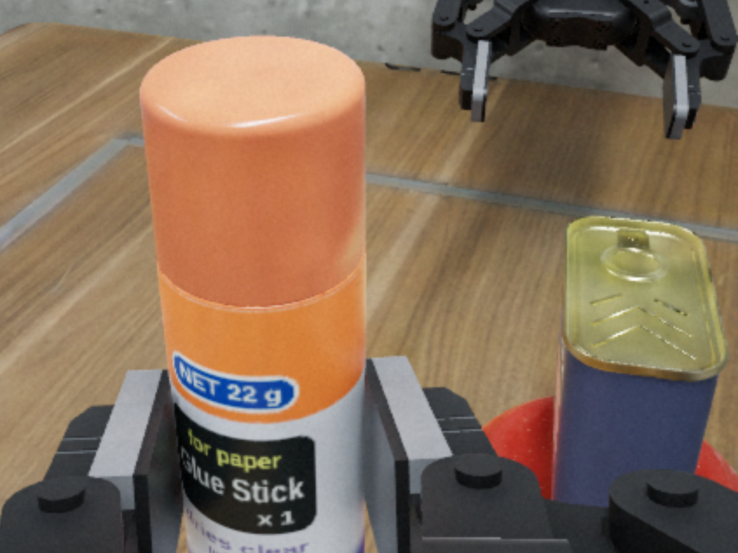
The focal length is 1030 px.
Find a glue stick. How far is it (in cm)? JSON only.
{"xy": [278, 382], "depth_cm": 12.9}
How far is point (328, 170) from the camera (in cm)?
11.8
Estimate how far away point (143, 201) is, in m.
0.753
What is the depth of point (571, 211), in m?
0.726
